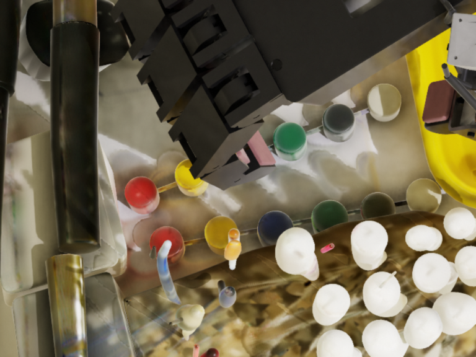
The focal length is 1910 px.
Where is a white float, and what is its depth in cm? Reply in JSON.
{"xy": [427, 240], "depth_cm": 95.7}
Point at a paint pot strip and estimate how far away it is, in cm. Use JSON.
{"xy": [341, 123], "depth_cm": 107.0}
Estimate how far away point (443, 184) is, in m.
1.027
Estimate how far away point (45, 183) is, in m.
1.019
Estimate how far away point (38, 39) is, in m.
1.061
